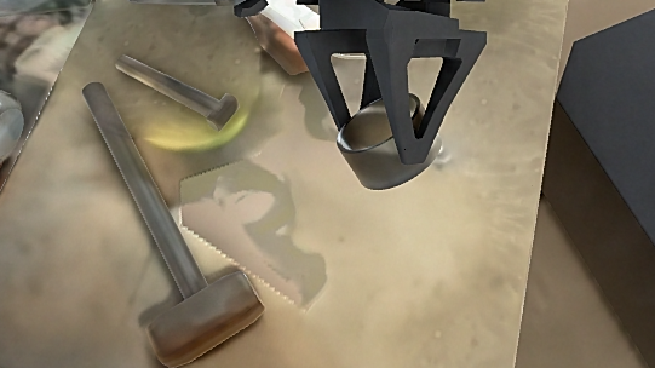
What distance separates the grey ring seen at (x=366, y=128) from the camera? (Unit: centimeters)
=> 43.0 cm.
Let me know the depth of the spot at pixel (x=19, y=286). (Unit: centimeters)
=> 63.7 cm.
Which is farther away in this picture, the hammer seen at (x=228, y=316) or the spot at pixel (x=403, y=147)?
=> The hammer seen at (x=228, y=316).
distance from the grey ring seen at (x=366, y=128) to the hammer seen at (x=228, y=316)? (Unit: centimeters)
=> 22.0 cm.
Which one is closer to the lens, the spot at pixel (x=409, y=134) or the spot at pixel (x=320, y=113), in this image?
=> The spot at pixel (x=409, y=134).
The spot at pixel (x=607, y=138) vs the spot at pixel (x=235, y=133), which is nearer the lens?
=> The spot at pixel (x=235, y=133).
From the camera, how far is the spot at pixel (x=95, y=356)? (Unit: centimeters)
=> 60.1 cm.
